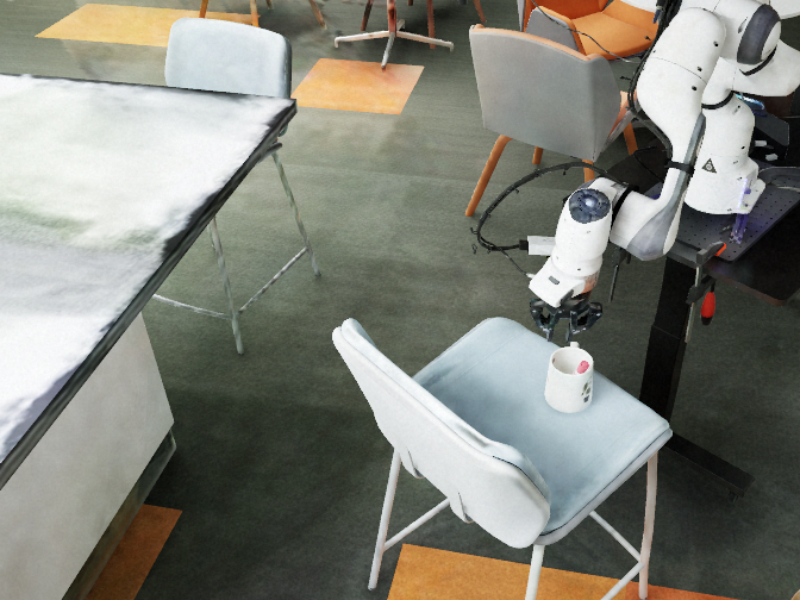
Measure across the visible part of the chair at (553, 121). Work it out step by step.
Physical size ~ 54.7 cm
Opposite edges: (483, 120), (630, 123)
Size in the image = sqrt((630 - 483)**2 + (123 - 120)**2) = 147 px
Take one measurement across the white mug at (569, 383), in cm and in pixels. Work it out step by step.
Physical size ~ 13.5 cm
Opposite edges: (569, 346), (569, 412)
Size in the image = 412 - 346 = 66 px
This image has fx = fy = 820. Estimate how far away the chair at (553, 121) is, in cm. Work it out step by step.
Distance from the camera = focal length * physical size / size in the image = 820 * 54.7 / 147 = 305.1 cm
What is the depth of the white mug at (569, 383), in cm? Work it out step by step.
Distance from the camera = focal length * physical size / size in the image = 820 * 13.5 / 66 = 167.7 cm
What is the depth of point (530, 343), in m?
1.845
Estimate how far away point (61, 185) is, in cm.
171.5
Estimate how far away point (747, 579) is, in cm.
206.0
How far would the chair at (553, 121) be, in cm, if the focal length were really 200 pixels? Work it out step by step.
Distance from the camera = focal length * physical size / size in the image = 200 * 54.7 / 147 = 74.4 cm
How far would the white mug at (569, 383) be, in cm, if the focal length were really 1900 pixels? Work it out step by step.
Distance from the camera = focal length * physical size / size in the image = 1900 * 13.5 / 66 = 388.6 cm
